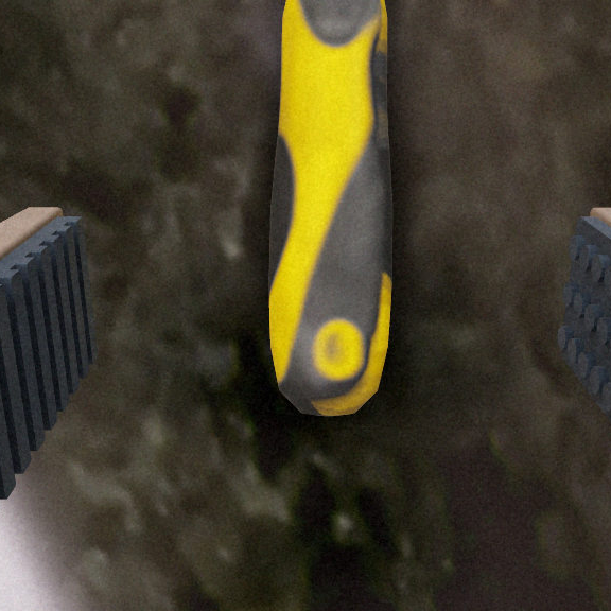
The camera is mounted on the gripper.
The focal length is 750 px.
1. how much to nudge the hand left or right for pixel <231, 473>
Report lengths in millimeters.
My estimate is 18 mm left.
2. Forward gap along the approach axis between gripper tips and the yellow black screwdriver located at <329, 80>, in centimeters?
Approx. 4 cm.
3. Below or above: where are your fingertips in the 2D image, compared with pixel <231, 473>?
The fingertips appear above pixel <231, 473> in the 2D image.
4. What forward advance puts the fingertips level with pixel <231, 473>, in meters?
Estimated 0.03 m.
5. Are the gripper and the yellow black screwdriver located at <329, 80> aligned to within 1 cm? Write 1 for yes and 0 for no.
0
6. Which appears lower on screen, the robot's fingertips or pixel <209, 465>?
In the photo, pixel <209, 465> appears lower than the robot's fingertips.
